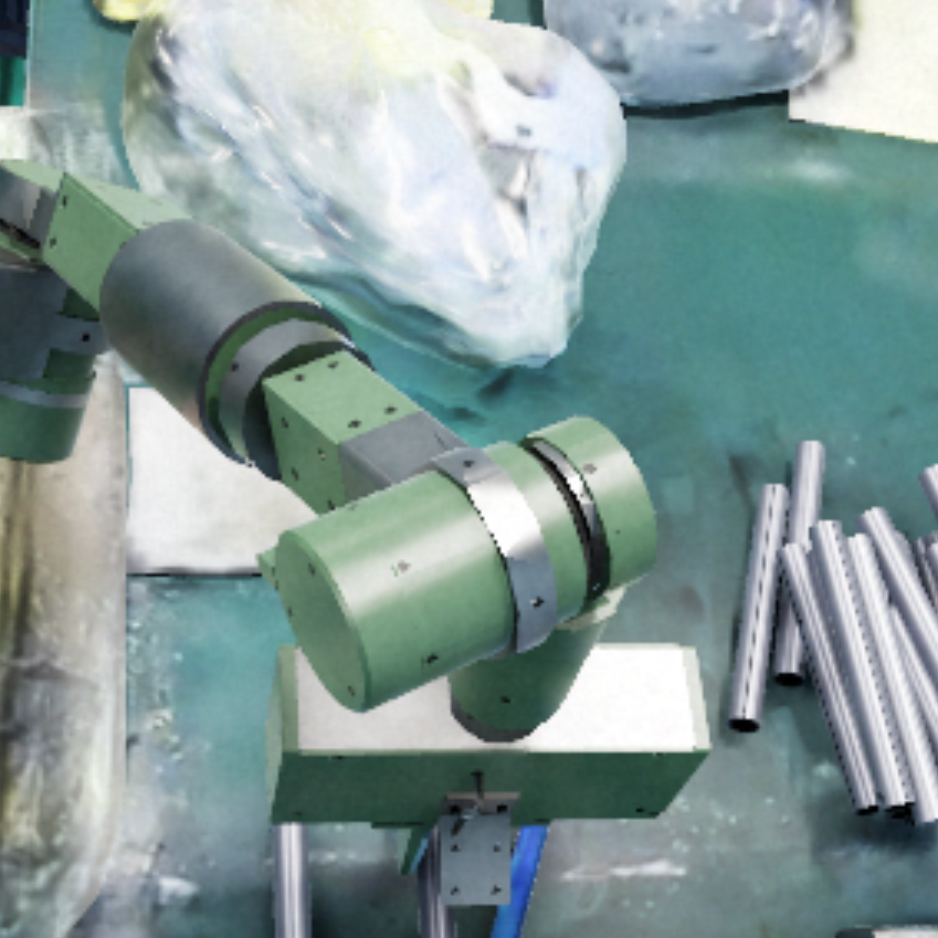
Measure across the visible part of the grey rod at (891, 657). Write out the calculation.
True span ≈ 14.2 cm
Endpoints: (861, 534), (933, 825)
Span in the image = sqrt((933 - 861)^2 + (825 - 534)^2) = 300 px
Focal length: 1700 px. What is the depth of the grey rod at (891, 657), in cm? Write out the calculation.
Depth = focal length * true span / span in the image = 1700 * 14.2 / 300 = 80.5 cm
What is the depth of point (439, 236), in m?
0.850
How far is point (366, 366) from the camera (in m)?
0.552
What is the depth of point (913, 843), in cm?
82.0
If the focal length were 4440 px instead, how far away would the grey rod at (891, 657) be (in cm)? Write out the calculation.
Depth = focal length * true span / span in the image = 4440 * 14.2 / 300 = 210.2 cm
